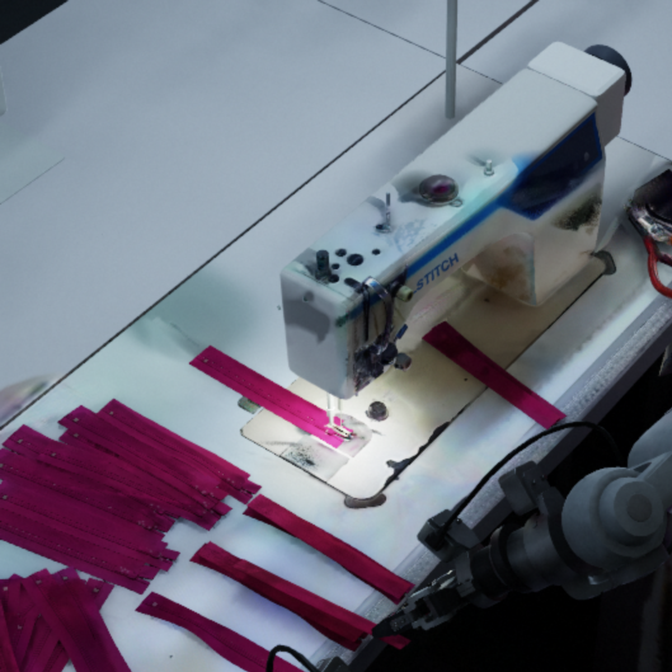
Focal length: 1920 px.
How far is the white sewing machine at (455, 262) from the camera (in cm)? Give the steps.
Actual size ≈ 59.5 cm
Endpoints: (268, 450), (623, 95)
Size in the image = sqrt((623 - 268)^2 + (450 - 95)^2) = 502 px
Distance from the camera = focal length * actual size / size in the image = 1920 * 59.5 / 502 = 227.6 cm
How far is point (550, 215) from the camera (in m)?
2.218
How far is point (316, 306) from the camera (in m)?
2.002
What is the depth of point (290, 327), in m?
2.058
